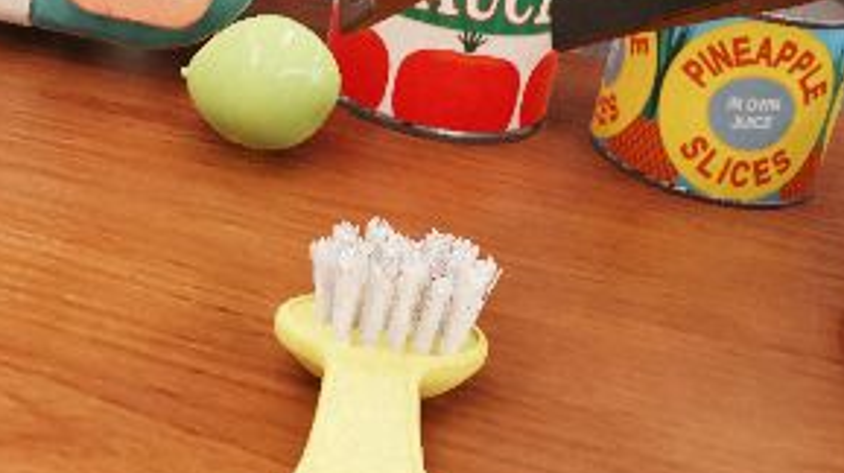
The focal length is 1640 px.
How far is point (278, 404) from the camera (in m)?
0.314
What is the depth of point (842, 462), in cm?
33.4
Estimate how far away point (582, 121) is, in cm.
48.7
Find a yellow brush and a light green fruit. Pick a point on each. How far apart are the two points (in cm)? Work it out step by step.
Yellow brush: at (369, 360), depth: about 31.0 cm
Light green fruit: at (238, 71), depth: about 40.3 cm
Offset in the image plane: about 7.0 cm
Depth offset = 40.3 - 31.0 = 9.3 cm
Straight-line distance = sqrt(offset in the image plane^2 + depth offset^2) = sqrt(7.0^2 + 9.3^2) = 11.6 cm
